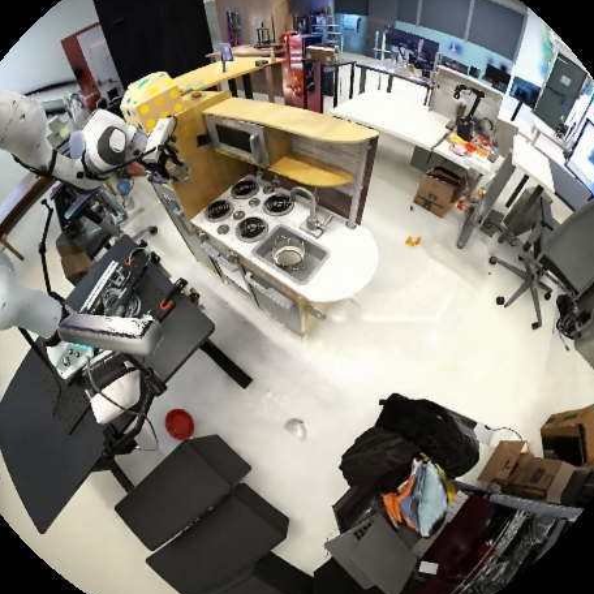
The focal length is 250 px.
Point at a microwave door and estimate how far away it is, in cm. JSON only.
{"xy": [231, 141], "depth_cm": 81.4}
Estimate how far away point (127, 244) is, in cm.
82.8
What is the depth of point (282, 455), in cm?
106.4
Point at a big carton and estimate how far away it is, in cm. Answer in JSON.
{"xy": [439, 201], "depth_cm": 160.7}
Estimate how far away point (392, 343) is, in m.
1.300
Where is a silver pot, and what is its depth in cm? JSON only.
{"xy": [280, 253], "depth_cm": 100.3}
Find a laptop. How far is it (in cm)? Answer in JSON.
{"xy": [381, 554], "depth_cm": 43.6}
